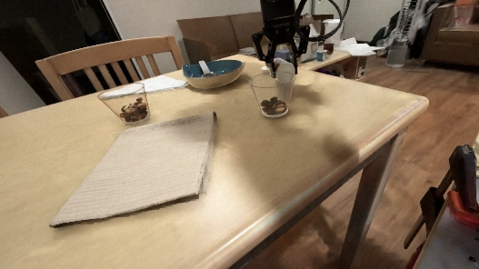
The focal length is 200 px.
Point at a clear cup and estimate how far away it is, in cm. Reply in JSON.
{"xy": [273, 102], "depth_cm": 36.1}
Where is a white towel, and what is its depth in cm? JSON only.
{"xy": [186, 152], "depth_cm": 31.1}
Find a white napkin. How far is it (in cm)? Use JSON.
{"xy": [174, 84], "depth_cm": 61.2}
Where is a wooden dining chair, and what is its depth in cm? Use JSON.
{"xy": [162, 43], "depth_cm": 85.4}
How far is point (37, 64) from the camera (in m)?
0.668
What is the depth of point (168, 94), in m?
0.567
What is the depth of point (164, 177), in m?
0.266
